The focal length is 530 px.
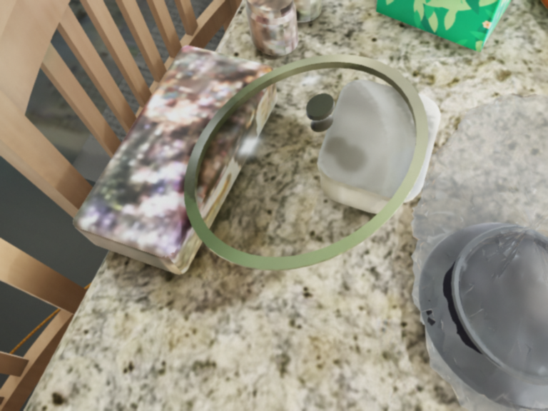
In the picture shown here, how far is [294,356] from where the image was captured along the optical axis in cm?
42.4

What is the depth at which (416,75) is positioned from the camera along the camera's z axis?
521mm

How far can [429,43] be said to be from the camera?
53.5 centimetres

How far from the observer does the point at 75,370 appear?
43.7 centimetres

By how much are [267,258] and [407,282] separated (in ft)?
0.424

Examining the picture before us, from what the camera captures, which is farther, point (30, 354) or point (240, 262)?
point (30, 354)

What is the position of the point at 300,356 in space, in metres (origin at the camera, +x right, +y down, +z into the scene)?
(0.021, 0.121, 0.424)

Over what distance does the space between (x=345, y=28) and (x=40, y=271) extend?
411 millimetres

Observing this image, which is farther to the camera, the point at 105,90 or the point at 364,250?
the point at 105,90

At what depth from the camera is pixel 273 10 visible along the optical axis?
1.604 ft

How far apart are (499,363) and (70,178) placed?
0.468m

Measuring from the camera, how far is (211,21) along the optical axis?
855 millimetres

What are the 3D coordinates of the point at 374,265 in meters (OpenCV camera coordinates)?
(0.085, 0.050, 0.448)

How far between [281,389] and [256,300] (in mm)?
74

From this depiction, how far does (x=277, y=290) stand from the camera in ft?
1.468

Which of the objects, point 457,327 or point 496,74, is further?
point 496,74

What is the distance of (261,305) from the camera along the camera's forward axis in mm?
444
